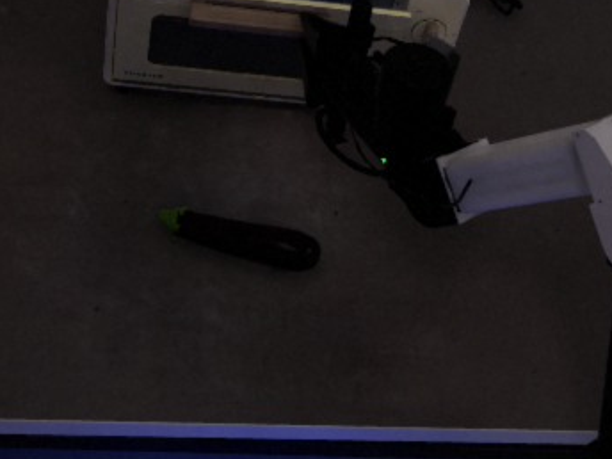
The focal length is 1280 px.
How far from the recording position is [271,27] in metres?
1.253

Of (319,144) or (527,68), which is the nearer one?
(319,144)

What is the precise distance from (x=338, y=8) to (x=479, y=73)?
1.056ft

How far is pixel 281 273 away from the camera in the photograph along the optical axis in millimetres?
1299

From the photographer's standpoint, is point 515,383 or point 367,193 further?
point 367,193

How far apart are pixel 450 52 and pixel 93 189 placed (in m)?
0.398

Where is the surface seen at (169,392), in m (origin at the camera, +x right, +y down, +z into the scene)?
(-0.125, 0.151, 1.192)

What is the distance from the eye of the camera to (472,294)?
1323 millimetres

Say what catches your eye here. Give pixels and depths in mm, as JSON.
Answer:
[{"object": "purple eggplant", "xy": [223, 233], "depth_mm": 1275}]

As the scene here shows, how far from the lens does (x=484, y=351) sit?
4.201 feet

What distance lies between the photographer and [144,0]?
125.9 cm

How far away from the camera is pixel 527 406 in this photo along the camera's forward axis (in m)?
1.247

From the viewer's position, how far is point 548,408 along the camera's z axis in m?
1.250

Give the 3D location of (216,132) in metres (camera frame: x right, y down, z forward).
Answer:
(-0.098, -0.106, 1.404)

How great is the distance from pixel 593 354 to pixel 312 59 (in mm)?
417

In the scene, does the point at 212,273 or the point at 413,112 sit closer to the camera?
the point at 413,112

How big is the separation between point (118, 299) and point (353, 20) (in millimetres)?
350

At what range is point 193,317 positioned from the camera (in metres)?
1.248
